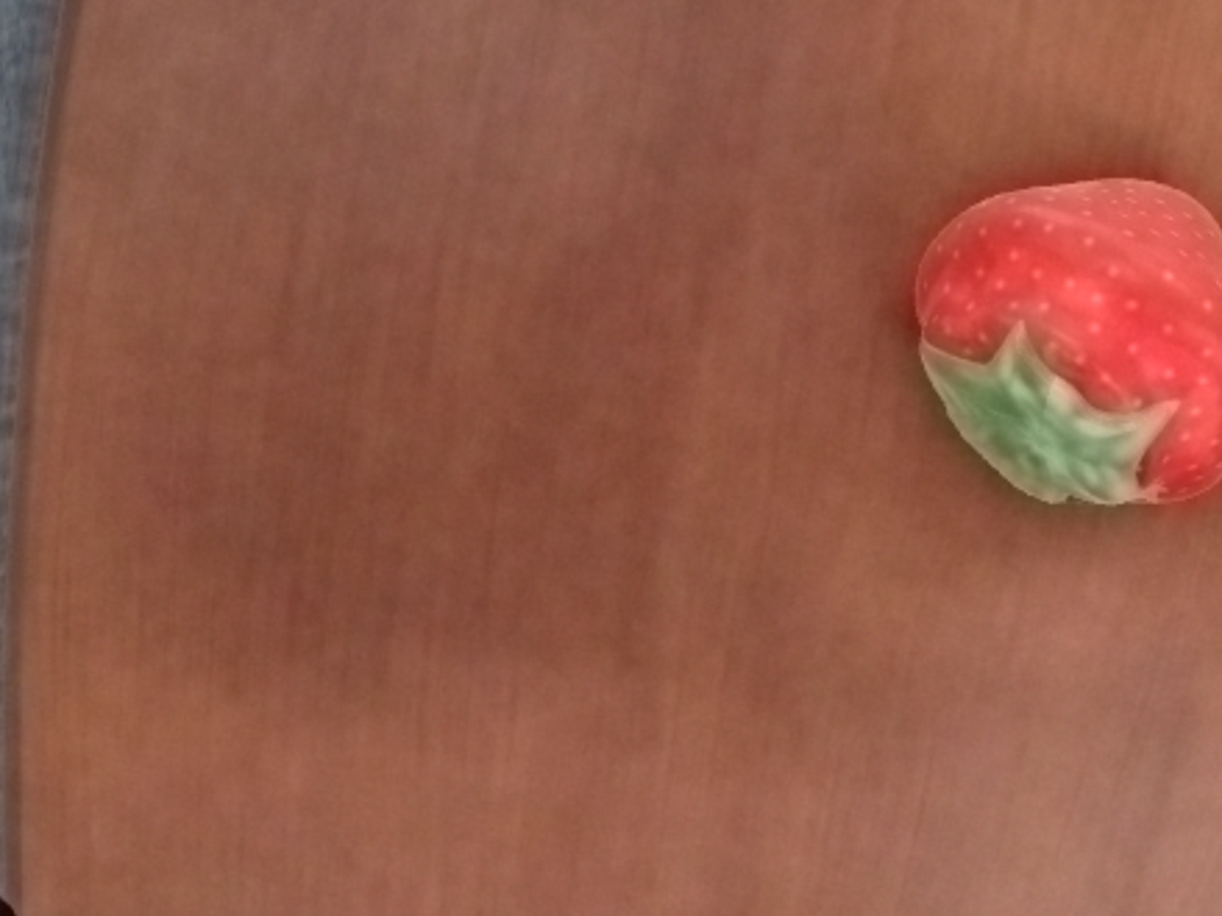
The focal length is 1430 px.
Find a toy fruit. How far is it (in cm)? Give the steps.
Position in the image: (1022, 343)
Endpoints: (1068, 183), (1106, 503)
Size in pixels = √((1106 - 1068)² + (503 - 183)²) = 322 px
Real size ≈ 3.6 cm
Depth = focal length · real size / size in pixels = 1430 · 3.6 / 322 = 16.0 cm
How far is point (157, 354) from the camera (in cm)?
19.1
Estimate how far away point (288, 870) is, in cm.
20.7
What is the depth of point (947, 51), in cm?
17.7
